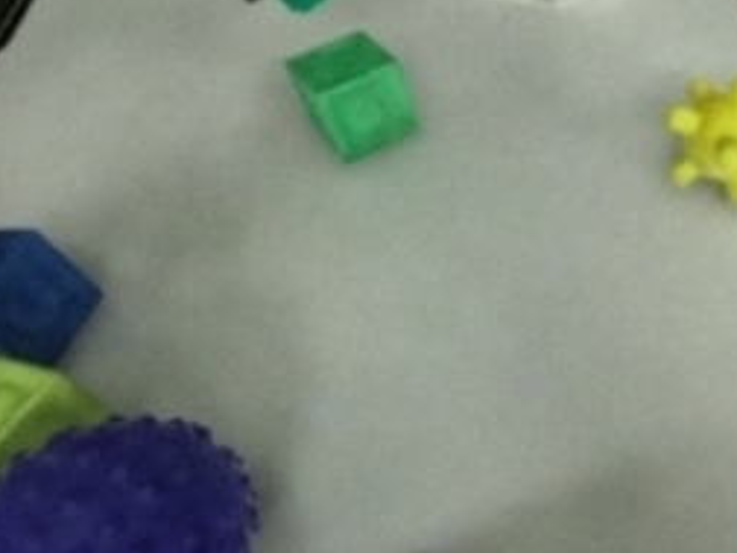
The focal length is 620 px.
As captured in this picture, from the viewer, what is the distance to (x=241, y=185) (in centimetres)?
44.5

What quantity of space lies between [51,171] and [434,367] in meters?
0.33

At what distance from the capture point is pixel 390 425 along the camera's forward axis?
0.973ft

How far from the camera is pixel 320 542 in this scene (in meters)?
0.28

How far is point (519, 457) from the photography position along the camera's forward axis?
264 mm

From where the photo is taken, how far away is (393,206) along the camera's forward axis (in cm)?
39.0

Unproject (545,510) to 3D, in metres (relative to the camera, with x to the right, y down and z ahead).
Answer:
(0.074, 0.094, 0.246)

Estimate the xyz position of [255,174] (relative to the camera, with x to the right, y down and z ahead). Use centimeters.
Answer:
(-5.9, -6.9, 44.9)

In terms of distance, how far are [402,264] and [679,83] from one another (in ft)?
0.77

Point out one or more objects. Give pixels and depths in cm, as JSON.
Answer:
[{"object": "purple ball", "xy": [86, 528], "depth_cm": 22.2}, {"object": "green block", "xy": [337, 77], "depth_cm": 40.2}, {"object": "yellow spiky toy", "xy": [732, 133], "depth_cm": 27.6}]

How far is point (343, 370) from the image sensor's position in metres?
0.33

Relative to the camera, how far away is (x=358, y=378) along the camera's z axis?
1.047ft

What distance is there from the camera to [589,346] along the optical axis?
28.3 cm
